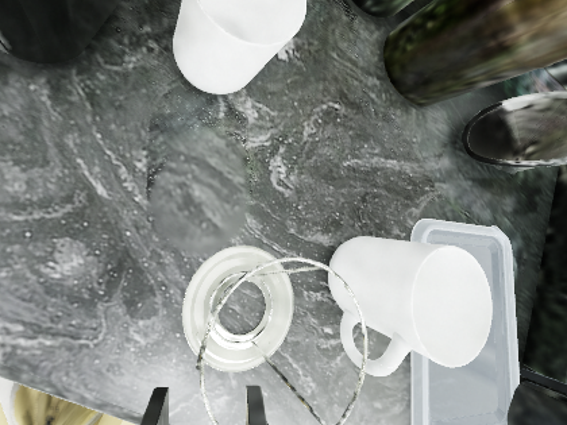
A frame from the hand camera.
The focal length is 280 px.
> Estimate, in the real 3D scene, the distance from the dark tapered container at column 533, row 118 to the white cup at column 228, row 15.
roughly 399 millimeters
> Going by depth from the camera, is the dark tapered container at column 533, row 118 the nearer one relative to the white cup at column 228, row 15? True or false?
false
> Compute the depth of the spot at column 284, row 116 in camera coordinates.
roughly 268 millimeters
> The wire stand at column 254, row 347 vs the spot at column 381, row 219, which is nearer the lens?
the wire stand at column 254, row 347
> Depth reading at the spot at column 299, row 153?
roughly 276 millimeters
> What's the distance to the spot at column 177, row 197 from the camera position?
roughly 218 millimeters
